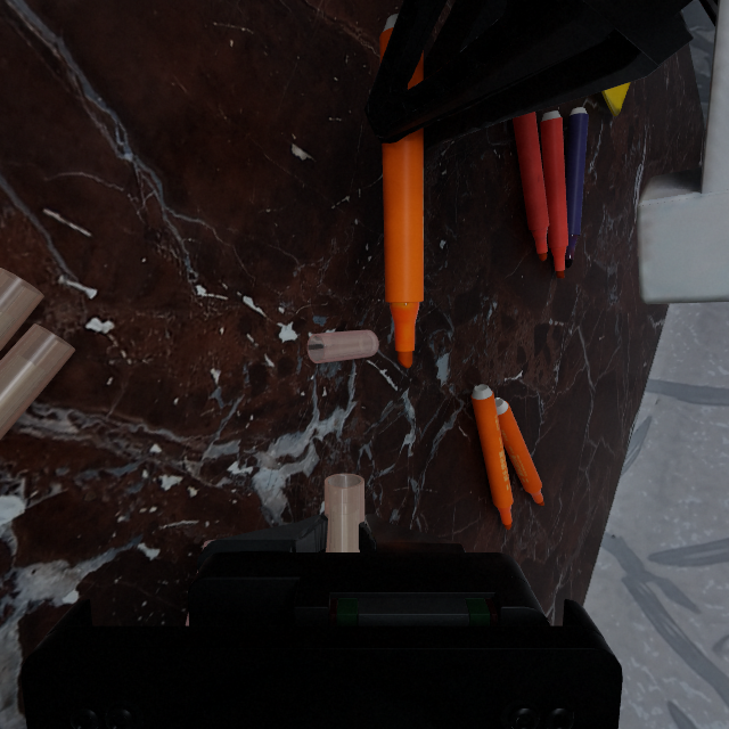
sensor-to-red pen located at x=558, y=213 distance (centimeters) ... 38.7
the orange pen located at x=497, y=458 / the translucent pen cap located at x=330, y=345 distance (centimeters) ... 17.7
the orange pen located at x=497, y=458 range from camera (centimeters) ... 35.5
the translucent pen cap located at x=330, y=345 z-depth (centimeters) ... 23.8
depth to the surface at x=75, y=189 (centimeters) ... 17.0
the surface at x=297, y=460 depth estimate (centimeters) ... 24.9
the surface at x=43, y=391 depth estimate (centimeters) ... 17.0
additional distance the surface at x=320, y=525 beyond the surface at x=512, y=7 (centimeters) ... 3.8
